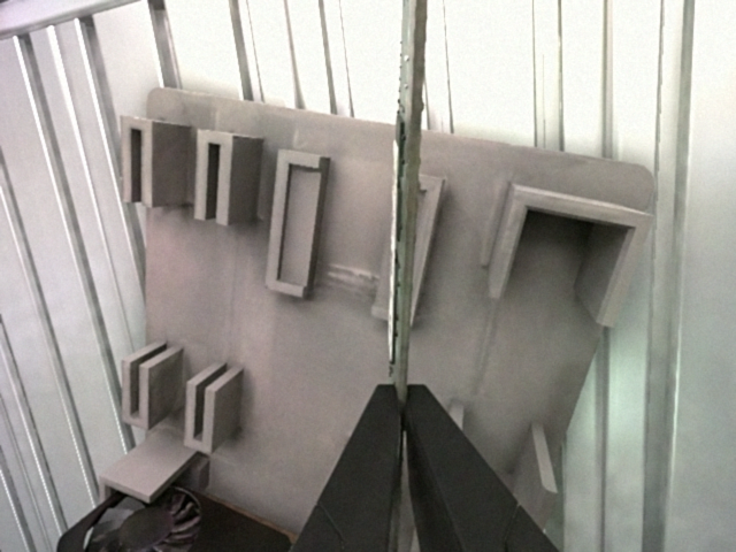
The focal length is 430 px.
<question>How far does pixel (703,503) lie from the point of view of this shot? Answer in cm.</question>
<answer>17.7 cm</answer>
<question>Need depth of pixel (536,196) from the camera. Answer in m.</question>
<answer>0.121 m</answer>
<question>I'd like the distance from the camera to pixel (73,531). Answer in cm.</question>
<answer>18.4 cm</answer>
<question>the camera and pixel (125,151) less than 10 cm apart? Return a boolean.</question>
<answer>false</answer>
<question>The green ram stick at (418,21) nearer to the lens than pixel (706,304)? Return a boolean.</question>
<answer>true</answer>
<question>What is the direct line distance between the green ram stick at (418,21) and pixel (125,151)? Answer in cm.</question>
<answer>15.8 cm</answer>
